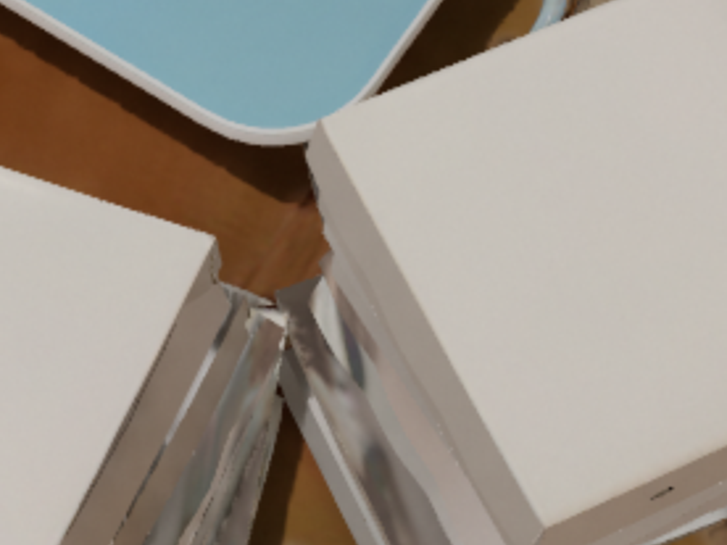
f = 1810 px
In this image, the depth of the point at (269, 175) is roughly 47.8 inches.
The point at (130, 427) sits 27.5 inches from the camera.
From where the picture was taken, the point at (325, 514) is about 44.4 inches away.
The point at (567, 483) lies at roughly 27.5 inches from the camera.
